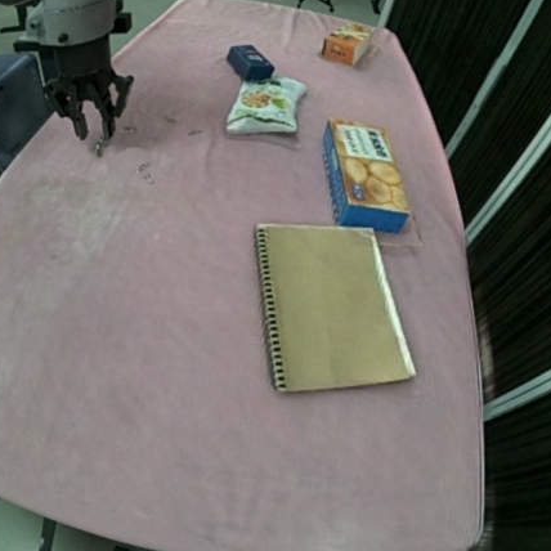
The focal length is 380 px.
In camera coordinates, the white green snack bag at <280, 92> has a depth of 63.8 centimeters.
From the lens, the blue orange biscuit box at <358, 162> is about 52.5 centimeters away.
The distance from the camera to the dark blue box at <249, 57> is 67.4 centimeters.
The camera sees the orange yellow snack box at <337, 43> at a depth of 79.6 centimeters.
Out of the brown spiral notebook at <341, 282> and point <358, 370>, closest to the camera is point <358, 370>.
